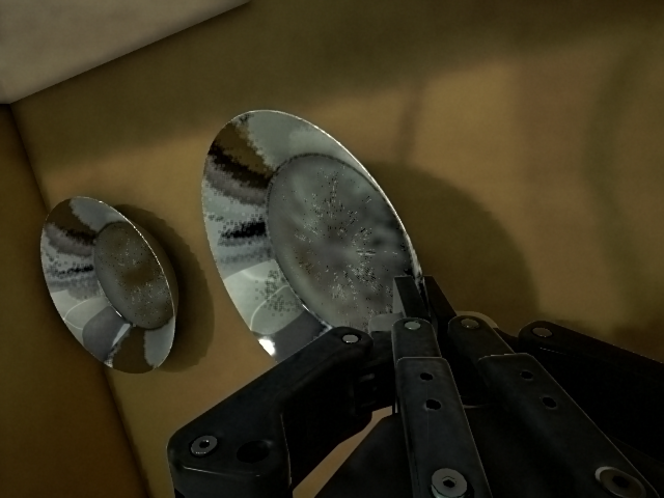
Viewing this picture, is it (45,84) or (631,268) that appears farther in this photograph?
(45,84)

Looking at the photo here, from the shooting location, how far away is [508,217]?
0.19 metres

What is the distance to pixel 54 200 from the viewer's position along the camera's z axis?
1.111 feet

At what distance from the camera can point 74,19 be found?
0.20 metres

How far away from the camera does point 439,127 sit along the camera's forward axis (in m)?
0.20

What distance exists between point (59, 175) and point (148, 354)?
153 mm

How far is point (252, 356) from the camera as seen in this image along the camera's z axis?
293 millimetres

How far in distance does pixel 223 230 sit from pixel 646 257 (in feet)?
0.62

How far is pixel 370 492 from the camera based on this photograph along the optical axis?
0.07 metres

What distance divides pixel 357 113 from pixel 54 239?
0.25m

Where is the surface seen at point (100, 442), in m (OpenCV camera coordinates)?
(-0.203, 0.169, 0.373)

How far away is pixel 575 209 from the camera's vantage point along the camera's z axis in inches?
7.14

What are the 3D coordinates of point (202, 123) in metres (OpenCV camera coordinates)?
(-0.077, -0.074, 0.253)

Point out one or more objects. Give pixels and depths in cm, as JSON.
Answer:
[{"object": "silver plate", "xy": [110, 313], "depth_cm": 34.2}]

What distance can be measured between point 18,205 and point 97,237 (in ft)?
0.22

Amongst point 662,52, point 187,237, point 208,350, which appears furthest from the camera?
point 208,350

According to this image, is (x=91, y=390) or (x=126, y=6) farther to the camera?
(x=91, y=390)

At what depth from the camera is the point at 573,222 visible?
0.18 metres
